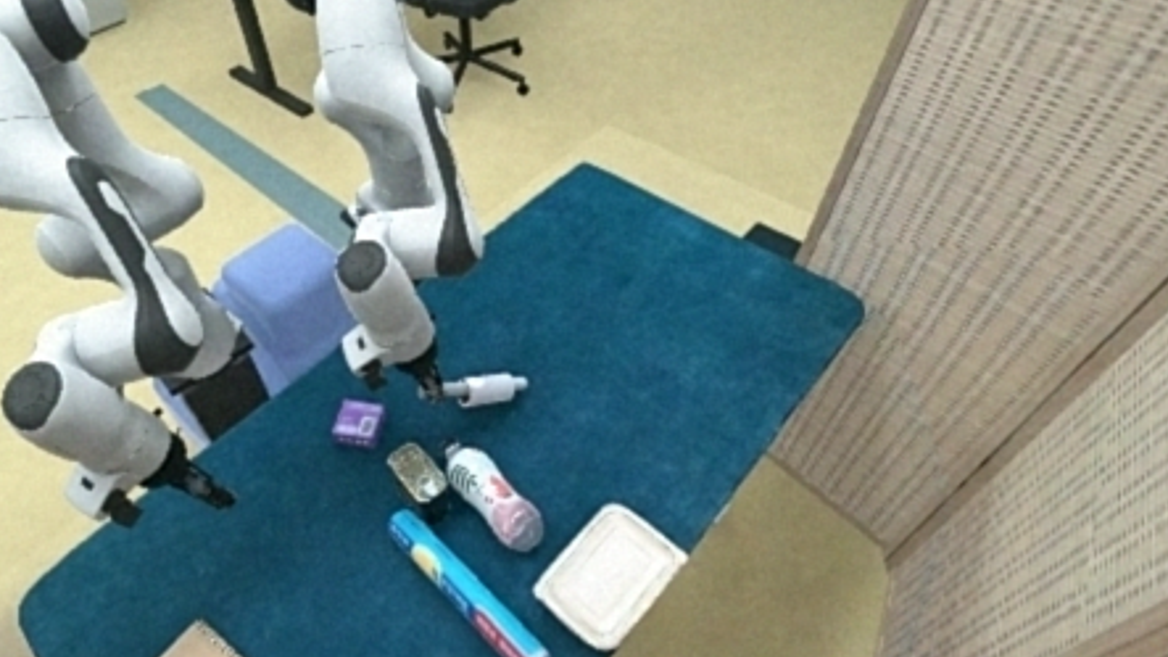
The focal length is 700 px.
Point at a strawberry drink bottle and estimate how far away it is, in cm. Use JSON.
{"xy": [470, 463], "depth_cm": 108.3}
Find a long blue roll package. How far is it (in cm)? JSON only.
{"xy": [409, 531], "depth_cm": 104.2}
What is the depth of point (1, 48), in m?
0.739
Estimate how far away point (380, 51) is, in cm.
88.7
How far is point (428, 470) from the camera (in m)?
1.062
